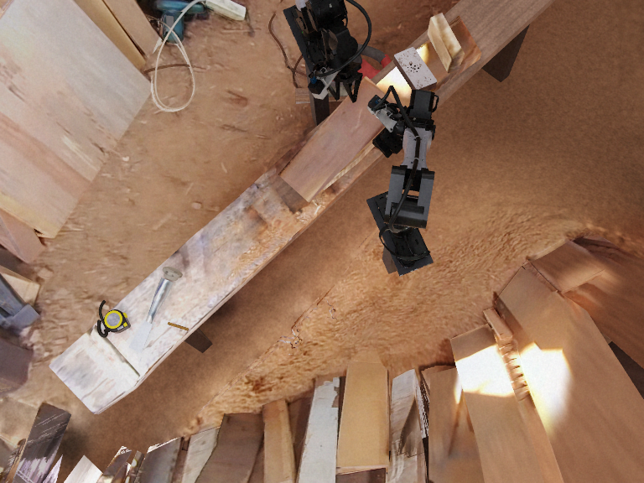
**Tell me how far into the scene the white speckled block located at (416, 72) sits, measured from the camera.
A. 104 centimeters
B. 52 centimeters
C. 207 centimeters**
C. 207 centimeters

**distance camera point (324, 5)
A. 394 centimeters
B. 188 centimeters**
B. 188 centimeters

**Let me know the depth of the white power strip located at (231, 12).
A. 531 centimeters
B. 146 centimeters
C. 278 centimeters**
C. 278 centimeters

